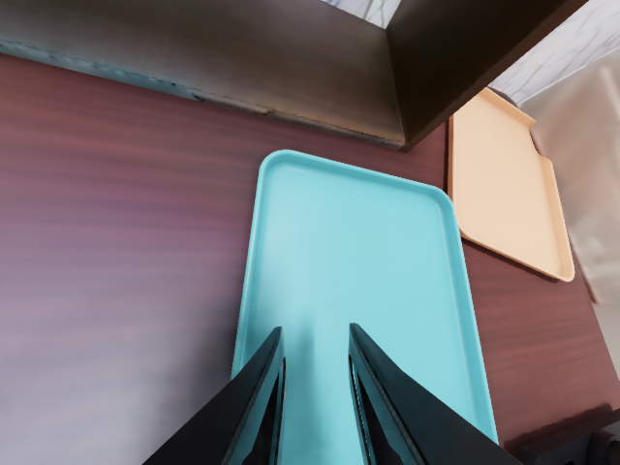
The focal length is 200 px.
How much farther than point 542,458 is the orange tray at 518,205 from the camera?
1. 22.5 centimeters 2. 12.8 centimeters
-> 2. 12.8 centimeters
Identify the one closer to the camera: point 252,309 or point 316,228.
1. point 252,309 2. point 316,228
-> 1. point 252,309
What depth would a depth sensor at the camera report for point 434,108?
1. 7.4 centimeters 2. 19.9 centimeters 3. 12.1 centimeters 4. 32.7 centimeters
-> 2. 19.9 centimeters
